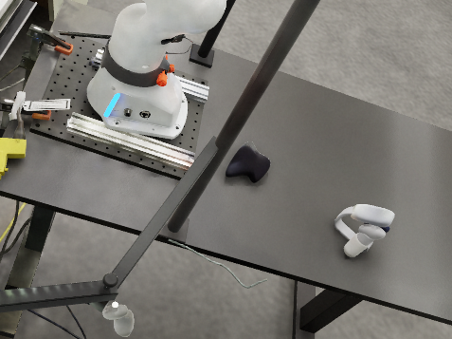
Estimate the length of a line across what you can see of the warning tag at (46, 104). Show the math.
Real size ≈ 9.3 cm
Edges: (22, 106), (70, 103)
Size in the image = √((70 − 22)² + (106 − 103)²) = 48 px
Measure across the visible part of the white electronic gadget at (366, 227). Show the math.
Real size ≈ 8.5 cm
Edges: (357, 204), (373, 242)
Size in the image = √((373 − 357)² + (242 − 204)²) = 41 px
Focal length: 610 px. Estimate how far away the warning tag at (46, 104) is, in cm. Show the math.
Distance = focal length × real size ÷ size in the image = 610 × 9.3 ÷ 48 = 118.2 cm
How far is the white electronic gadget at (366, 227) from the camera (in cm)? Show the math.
Distance = focal length × real size ÷ size in the image = 610 × 8.5 ÷ 41 = 126.5 cm
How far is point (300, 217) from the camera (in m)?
1.330
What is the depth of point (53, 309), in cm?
188.2
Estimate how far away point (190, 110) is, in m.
1.394
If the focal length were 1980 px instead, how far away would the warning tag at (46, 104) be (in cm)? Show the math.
Distance = focal length × real size ÷ size in the image = 1980 × 9.3 ÷ 48 = 383.6 cm
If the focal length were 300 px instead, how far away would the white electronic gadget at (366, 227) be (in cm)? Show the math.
Distance = focal length × real size ÷ size in the image = 300 × 8.5 ÷ 41 = 62.2 cm
